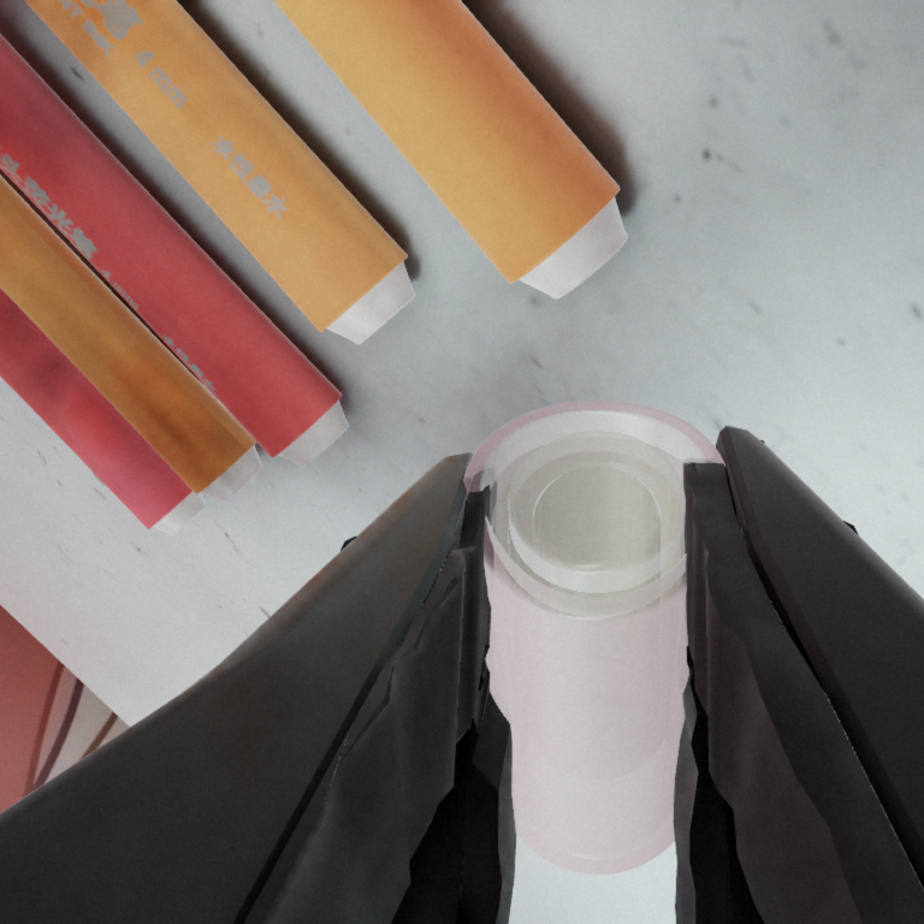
Is the red pen @ column 34, row 140 located on the left relative to the gripper in this image? Return JSON.
Answer:
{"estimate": true}
How much approach distance remains between the fingertips and the red pen @ column 34, row 140 in centimeters? Return JSON.
Answer:
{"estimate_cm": 12.8}
What lateral offset separates the orange pen @ column 205, row 100 from the gripper's fingertips in centimeters? Return JSON. Positive means right.
Answer:
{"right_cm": -5.1}
The orange pen @ column 205, row 100 — how far ahead of the fingertips along the approach axis in centimeters? Return JSON.
Answer:
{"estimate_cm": 9.7}
